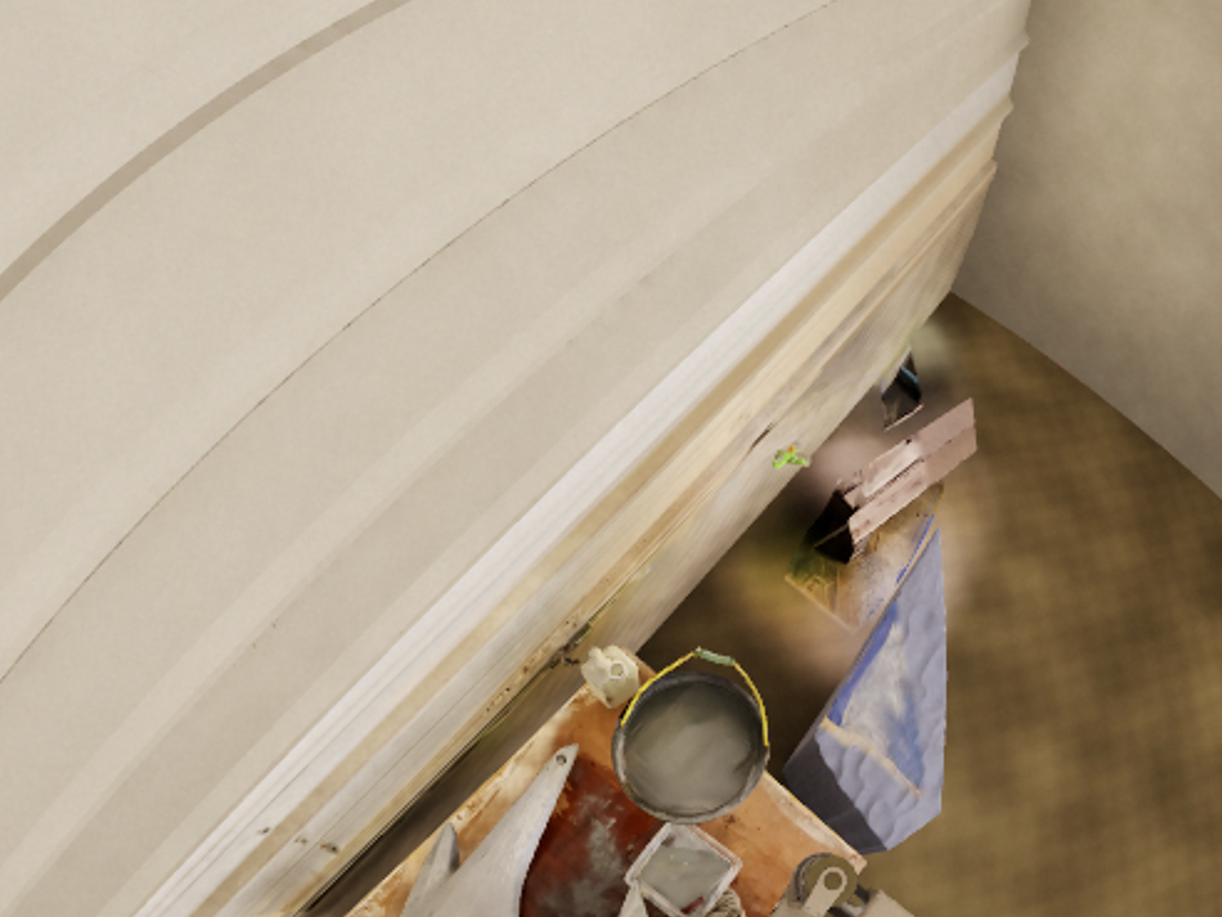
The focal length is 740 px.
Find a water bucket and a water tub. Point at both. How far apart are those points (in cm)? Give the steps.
Water bucket: at (676, 734), depth: about 136.1 cm
Water tub: at (691, 868), depth: about 137.7 cm
Gap across the image: about 29.0 cm
Depth gap = 137.7 - 136.1 = 1.6 cm
Total distance = sqrt(gap across the image^2 + depth gap^2) = sqrt(29.0^2 + 1.6^2) = 29.0 cm
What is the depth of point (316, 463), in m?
0.785
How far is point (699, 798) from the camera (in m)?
1.307
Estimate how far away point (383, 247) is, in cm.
64.9
